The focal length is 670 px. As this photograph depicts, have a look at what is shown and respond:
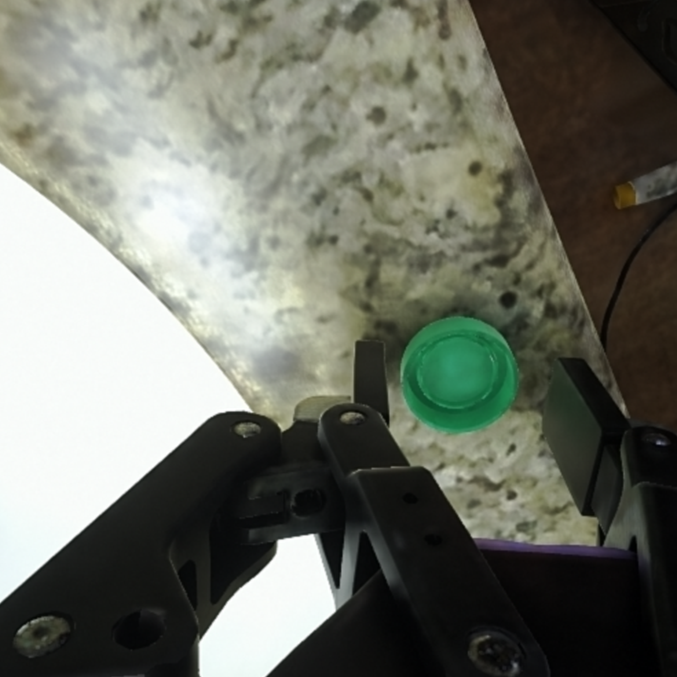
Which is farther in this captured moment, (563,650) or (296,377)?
(296,377)

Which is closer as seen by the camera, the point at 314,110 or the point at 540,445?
the point at 314,110

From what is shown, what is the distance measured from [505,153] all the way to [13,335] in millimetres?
286

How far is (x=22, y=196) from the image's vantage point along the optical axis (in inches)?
11.52

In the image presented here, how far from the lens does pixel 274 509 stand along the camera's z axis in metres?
0.119

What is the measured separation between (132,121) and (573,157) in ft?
2.993

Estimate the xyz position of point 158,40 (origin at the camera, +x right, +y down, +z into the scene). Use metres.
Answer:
(-0.040, -0.067, 0.152)

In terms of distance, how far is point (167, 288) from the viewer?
175 millimetres

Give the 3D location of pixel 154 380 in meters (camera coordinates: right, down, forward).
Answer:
(-0.093, 0.021, 0.345)

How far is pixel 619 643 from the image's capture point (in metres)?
0.081

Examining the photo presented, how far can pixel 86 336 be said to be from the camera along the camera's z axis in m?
0.342

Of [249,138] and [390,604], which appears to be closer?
[390,604]

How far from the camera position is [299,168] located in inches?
6.35

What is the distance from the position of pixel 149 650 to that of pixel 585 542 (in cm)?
16.2

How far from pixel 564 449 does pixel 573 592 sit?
6.6 cm

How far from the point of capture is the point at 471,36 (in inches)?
5.92

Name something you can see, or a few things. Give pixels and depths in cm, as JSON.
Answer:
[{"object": "tube", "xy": [669, 175], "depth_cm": 93.9}]

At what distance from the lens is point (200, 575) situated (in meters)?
0.102
